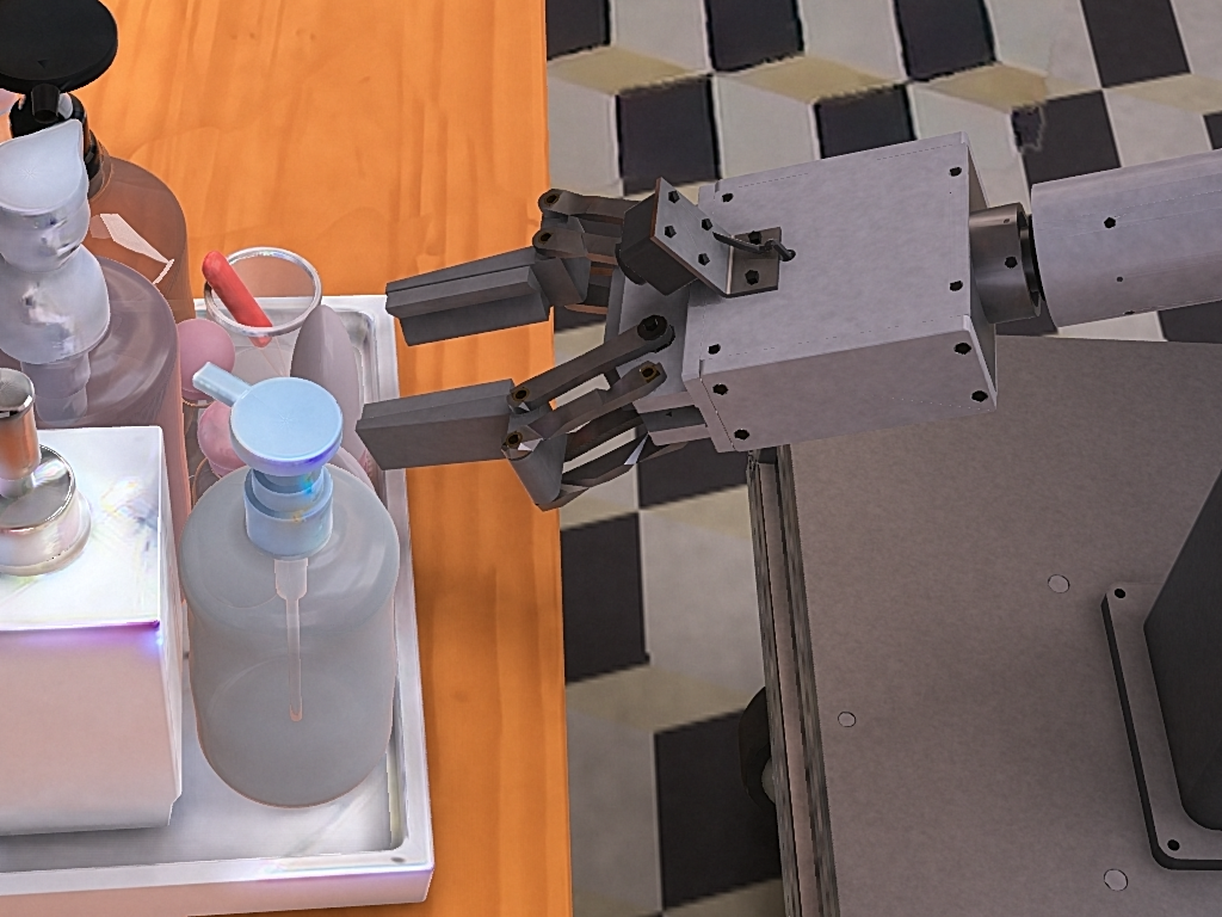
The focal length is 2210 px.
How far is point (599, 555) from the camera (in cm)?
176.6
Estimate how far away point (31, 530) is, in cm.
62.6
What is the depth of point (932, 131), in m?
2.112
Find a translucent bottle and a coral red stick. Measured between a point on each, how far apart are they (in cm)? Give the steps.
Translucent bottle: pixel (272, 640), depth ≈ 66.3 cm
Coral red stick: pixel (213, 271), depth ≈ 81.1 cm
Difference in the image plane ≈ 13.1 cm
Depth difference = 81.1 - 66.3 = 14.8 cm
Distance = √(difference in the image plane² + depth difference²) = √(13.1² + 14.8²) = 19.8 cm
